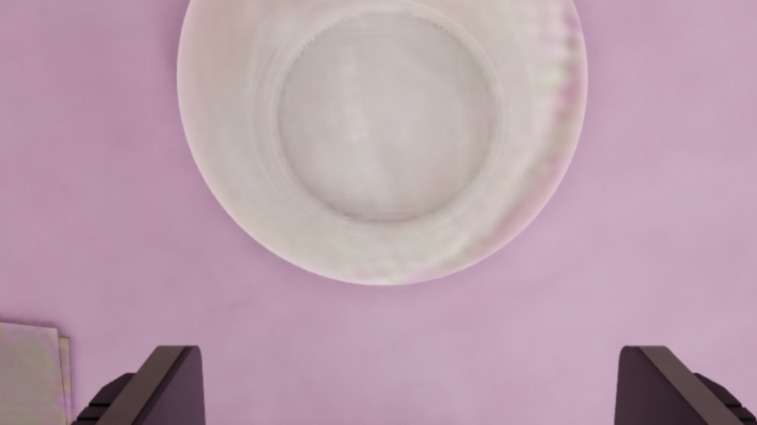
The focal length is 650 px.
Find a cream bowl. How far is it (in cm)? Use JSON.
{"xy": [309, 53], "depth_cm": 14.2}
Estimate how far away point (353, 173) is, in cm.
15.1
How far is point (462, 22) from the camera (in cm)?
13.9
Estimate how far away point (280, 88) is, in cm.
14.3
